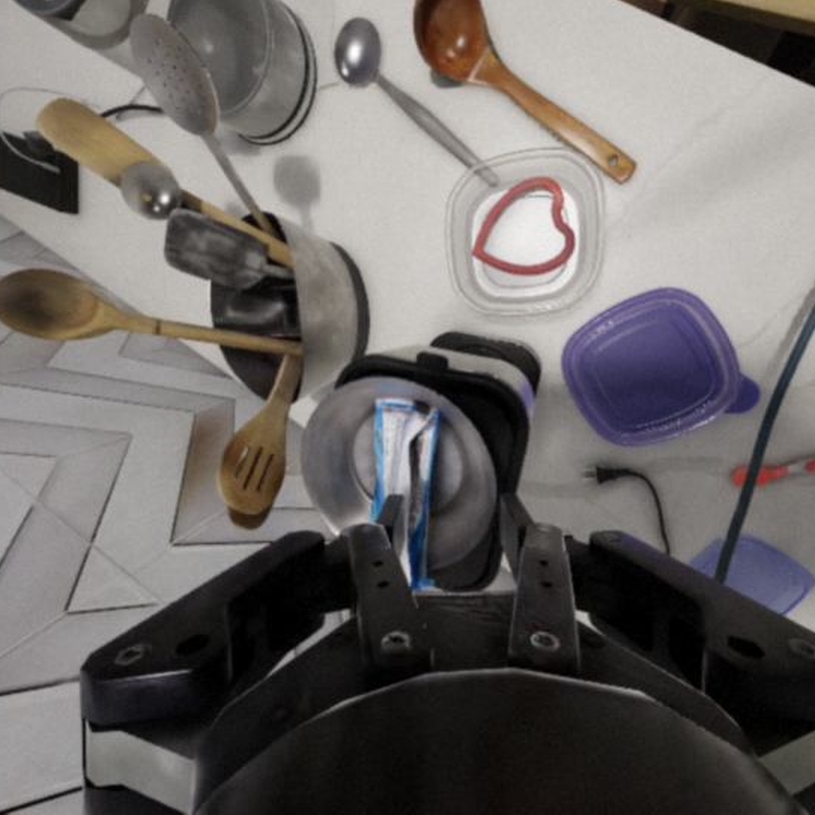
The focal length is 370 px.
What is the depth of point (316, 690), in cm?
6.1
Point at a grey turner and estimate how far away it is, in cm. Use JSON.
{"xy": [209, 260], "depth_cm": 37.8}
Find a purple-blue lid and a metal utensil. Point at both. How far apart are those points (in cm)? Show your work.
Purple-blue lid: pixel (627, 406), depth ≈ 44.2 cm
Metal utensil: pixel (357, 68), depth ≈ 44.6 cm
Offset across the image ≈ 52.7 cm
Depth offset = 44.6 − 44.2 = 0.4 cm
Distance = √(offset across the image² + depth offset²) = √(52.7² + 0.4²) = 52.7 cm
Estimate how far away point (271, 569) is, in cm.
9.4
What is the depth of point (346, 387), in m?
0.227
